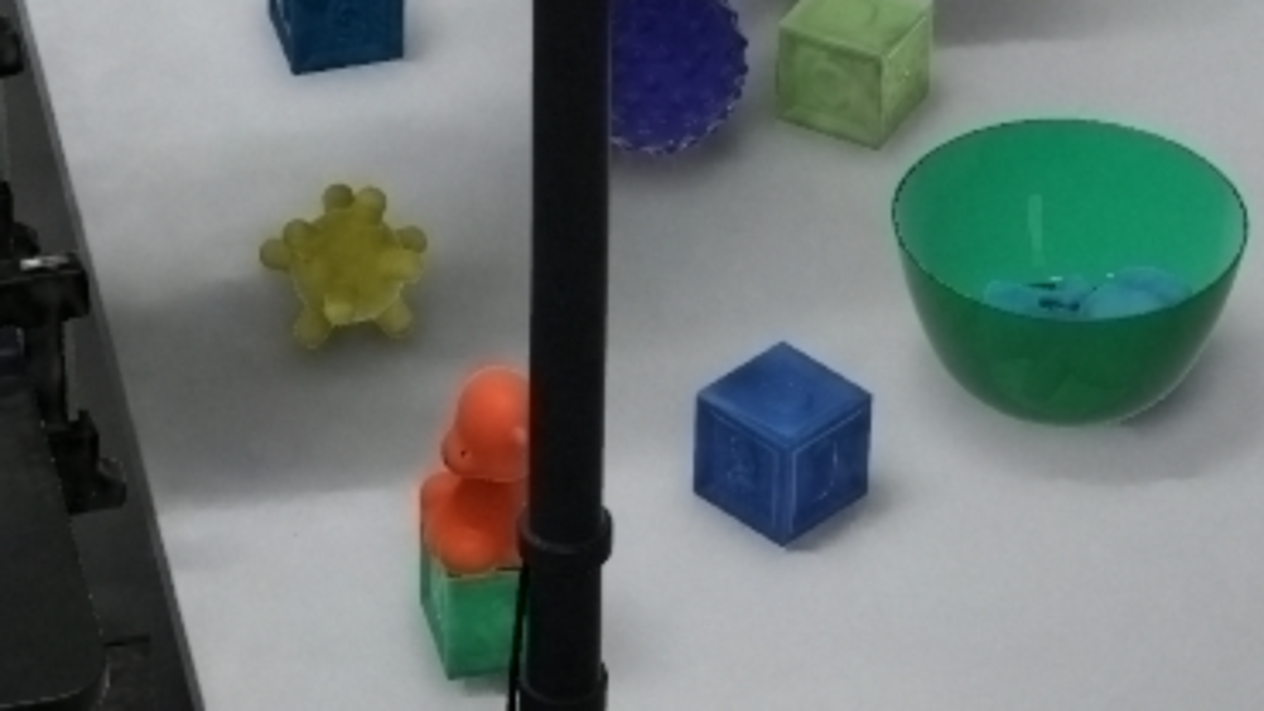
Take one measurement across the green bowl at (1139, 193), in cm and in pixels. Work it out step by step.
Physical size ≈ 14.0 cm
Edge pixels: (902, 273), (1236, 273)
Size in the image = 1236 - 902 = 334 px
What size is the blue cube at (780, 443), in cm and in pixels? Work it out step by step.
Physical size ≈ 7.3 cm
Edge pixels: (737, 518), (826, 368)
Size in the image = √((826 - 737)² + (518 - 368)²) = 174 px
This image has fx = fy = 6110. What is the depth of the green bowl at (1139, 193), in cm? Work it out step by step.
Depth = focal length × physical size / size in the image = 6110 × 14.0 / 334 = 256.1 cm
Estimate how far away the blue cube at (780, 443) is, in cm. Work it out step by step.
Depth = focal length × physical size / size in the image = 6110 × 7.3 / 174 = 256.3 cm
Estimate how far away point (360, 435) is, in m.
2.619
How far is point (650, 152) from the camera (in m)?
2.797
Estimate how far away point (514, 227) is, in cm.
274.8
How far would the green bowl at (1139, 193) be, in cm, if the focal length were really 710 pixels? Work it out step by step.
Depth = focal length × physical size / size in the image = 710 × 14.0 / 334 = 29.8 cm
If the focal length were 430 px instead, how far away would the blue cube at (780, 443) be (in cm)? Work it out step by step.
Depth = focal length × physical size / size in the image = 430 × 7.3 / 174 = 18.0 cm
